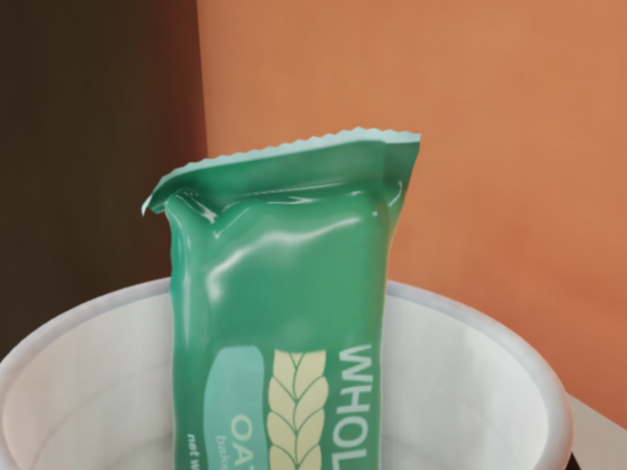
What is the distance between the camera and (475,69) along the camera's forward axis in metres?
0.36

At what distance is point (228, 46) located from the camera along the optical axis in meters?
0.51

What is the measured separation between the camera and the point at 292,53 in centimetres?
46.0

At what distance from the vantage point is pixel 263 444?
0.15 meters

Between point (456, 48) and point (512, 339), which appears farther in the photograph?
point (456, 48)

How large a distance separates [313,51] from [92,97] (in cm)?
14.8

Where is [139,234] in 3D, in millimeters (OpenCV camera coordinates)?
(-119, -1, 565)

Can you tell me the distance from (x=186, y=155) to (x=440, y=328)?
1.374 feet

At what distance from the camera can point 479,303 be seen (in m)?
0.40

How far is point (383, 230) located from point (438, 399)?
39mm

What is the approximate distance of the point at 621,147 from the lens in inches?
12.37

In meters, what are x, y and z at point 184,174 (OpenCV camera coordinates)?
(-0.024, -0.011, 0.154)

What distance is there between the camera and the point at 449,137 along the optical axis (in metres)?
0.38

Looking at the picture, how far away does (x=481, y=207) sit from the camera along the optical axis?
38.3 centimetres

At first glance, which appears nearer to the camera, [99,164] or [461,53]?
[461,53]

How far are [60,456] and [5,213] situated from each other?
1.236 feet

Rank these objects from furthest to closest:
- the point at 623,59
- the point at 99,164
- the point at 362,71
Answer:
the point at 99,164 → the point at 362,71 → the point at 623,59
